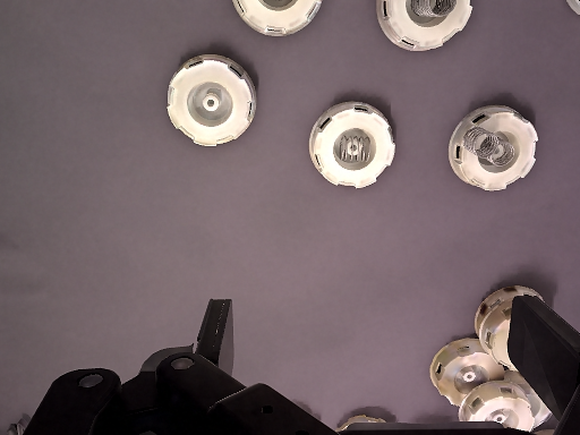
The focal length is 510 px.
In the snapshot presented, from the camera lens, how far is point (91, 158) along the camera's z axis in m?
0.40

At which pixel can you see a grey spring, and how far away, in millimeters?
[467, 145], 380 millimeters

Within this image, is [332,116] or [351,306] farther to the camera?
[351,306]

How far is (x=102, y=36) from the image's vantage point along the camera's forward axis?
0.36m

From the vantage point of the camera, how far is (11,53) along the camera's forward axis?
1.201ft

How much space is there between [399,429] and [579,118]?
0.39 meters

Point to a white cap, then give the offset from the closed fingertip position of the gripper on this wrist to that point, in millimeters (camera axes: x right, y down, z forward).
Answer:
(196,104), offset (-95, -114, 207)

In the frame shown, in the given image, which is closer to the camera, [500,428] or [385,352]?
[500,428]

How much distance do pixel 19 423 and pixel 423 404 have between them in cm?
37.8

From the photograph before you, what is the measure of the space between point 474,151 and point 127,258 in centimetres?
28.6

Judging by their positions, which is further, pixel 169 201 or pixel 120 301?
pixel 120 301

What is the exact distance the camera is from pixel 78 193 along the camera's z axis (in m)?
0.41

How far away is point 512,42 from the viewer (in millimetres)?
380

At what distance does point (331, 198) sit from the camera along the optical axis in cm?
41.8

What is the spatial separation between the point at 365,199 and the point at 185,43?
183 millimetres

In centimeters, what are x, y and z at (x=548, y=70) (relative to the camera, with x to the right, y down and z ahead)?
(19.6, -11.1, 38.9)

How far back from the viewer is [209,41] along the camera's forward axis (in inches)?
14.56

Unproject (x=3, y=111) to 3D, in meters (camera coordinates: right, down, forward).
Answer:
(-0.212, -0.078, 0.380)

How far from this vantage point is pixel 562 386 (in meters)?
0.13
